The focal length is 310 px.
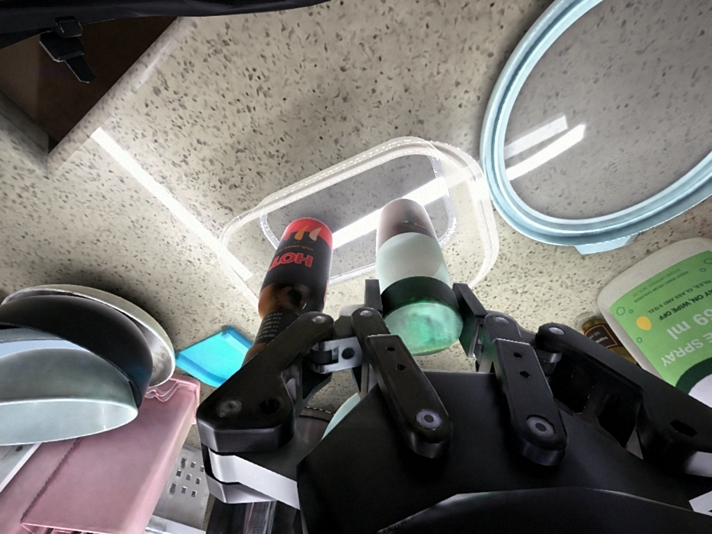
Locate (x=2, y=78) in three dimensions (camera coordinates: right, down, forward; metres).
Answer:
(-0.313, -0.167, 0.273)

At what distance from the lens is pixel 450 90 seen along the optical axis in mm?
208

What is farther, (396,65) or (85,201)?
(85,201)

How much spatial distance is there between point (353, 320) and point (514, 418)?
6.3cm

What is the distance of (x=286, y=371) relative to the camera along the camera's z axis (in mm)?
94

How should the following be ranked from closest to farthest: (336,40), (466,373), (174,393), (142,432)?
(466,373) < (336,40) < (142,432) < (174,393)

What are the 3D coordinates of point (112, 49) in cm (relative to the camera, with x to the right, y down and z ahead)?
(-31.5, -28.2, 40.0)

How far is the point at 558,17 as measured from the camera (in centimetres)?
17.8

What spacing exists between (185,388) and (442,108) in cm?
48.0

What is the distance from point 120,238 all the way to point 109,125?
110mm

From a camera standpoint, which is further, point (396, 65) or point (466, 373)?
point (396, 65)

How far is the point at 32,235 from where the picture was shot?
0.300 meters

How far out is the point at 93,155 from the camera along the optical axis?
24.8 centimetres

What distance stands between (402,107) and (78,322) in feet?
1.117

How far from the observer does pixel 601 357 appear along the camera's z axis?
0.333 ft

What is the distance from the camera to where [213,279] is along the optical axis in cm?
32.5

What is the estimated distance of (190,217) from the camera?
279 millimetres
